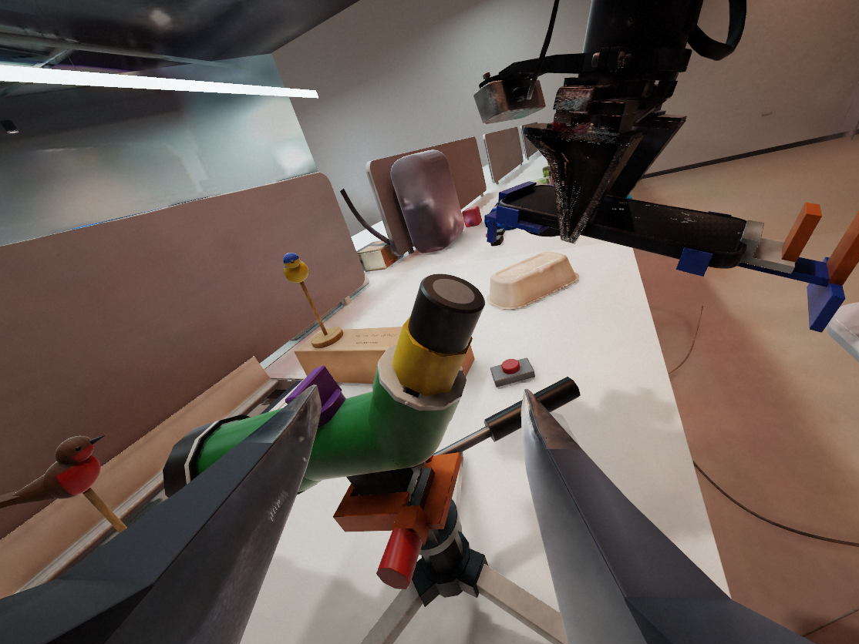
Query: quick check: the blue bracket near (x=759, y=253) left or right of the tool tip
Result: Right.
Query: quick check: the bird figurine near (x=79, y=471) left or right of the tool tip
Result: Left.
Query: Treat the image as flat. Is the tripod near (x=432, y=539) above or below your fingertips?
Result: Below.
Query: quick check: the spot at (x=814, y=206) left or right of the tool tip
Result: Right.
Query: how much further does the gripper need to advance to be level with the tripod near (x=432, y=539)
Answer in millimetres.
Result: 29 millimetres.
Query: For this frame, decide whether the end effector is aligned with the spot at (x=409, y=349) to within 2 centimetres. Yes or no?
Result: Yes.
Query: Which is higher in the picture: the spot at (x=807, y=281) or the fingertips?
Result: The spot at (x=807, y=281).
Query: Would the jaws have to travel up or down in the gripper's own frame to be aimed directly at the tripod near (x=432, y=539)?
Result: Down.
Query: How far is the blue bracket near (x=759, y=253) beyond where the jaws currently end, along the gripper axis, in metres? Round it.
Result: 0.12 metres.
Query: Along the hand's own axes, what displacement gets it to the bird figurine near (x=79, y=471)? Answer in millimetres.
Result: 314 millimetres left / 199 millimetres down / 104 millimetres forward.
